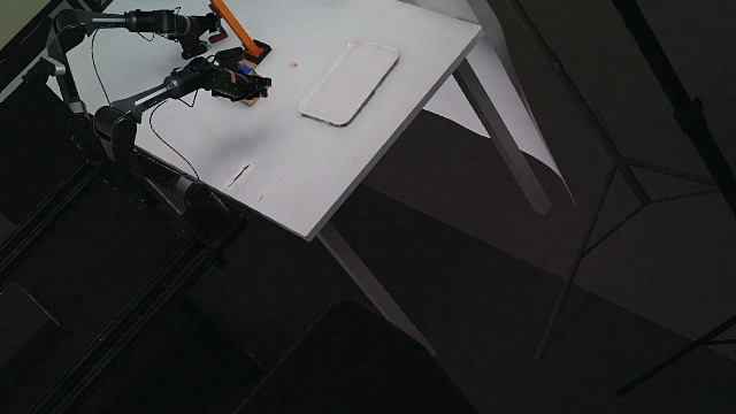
Euclidean distance the post at (230, 22) to the white tray at (338, 106) = 0.43 metres
the white tray at (338, 106) camera distance = 3.09 metres
the post at (230, 22) depth value = 3.29 metres
the spot at (323, 129) / the spot at (81, 211) distance = 0.77 metres
camera depth of the spot at (399, 77) = 3.05 metres
